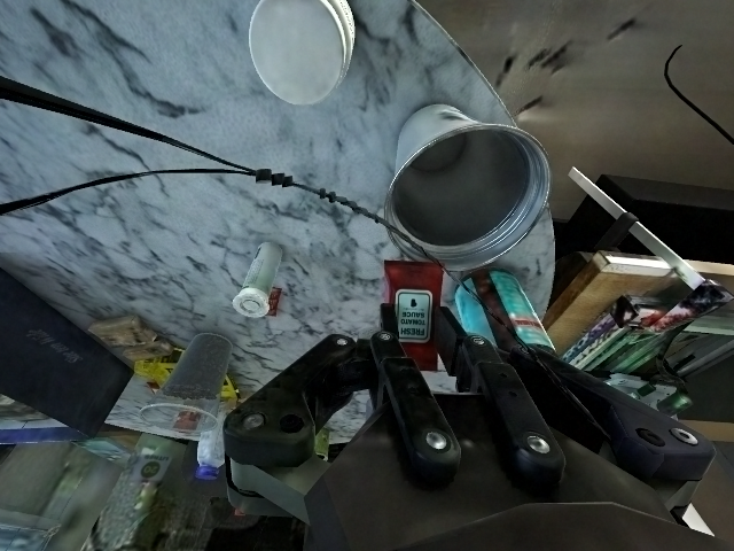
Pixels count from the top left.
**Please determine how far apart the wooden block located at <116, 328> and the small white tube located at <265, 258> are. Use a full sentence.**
The direct distance between the wooden block located at <116, 328> and the small white tube located at <265, 258> works out to 30.0 centimetres.

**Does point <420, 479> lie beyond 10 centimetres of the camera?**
No

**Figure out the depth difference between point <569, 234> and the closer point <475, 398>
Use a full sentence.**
Point <569, 234> is more remote from the camera than point <475, 398> by 93.5 centimetres.

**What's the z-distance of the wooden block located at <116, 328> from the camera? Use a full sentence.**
Relative to the camera, the wooden block located at <116, 328> sits at a depth of 43.8 centimetres.

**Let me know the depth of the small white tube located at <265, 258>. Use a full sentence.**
Measured from the camera, the small white tube located at <265, 258> is 32.4 centimetres away.

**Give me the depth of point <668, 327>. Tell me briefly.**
The distance between the lens and point <668, 327> is 41.6 centimetres.

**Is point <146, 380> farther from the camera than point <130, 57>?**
Yes

